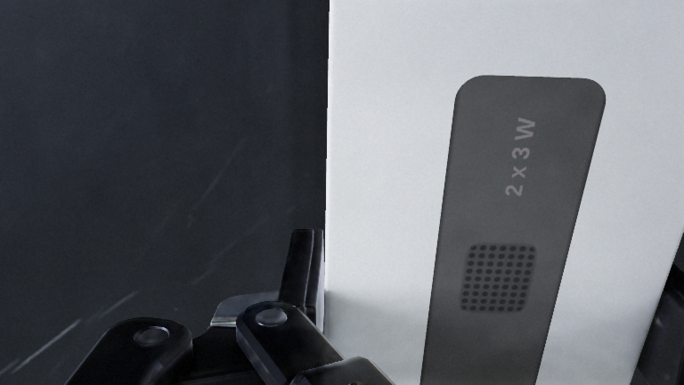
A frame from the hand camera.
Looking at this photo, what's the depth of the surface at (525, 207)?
124 mm.

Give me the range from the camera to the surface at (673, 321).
The surface at (673, 321) sits about 132 mm away.

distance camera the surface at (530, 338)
141 mm from the camera.

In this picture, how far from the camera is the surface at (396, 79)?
I'd estimate 111 mm.

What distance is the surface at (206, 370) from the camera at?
I'd estimate 113 mm.

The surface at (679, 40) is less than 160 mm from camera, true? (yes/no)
Yes

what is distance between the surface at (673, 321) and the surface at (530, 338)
The distance is about 26 mm.

